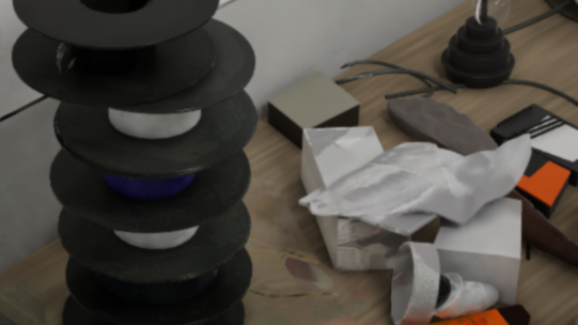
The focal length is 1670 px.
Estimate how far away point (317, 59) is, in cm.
223.3
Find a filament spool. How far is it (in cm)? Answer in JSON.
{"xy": [126, 145], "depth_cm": 163.2}
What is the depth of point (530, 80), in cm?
225.3
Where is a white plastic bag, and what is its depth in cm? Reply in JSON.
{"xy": [430, 181], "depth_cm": 190.2}
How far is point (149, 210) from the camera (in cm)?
166.2
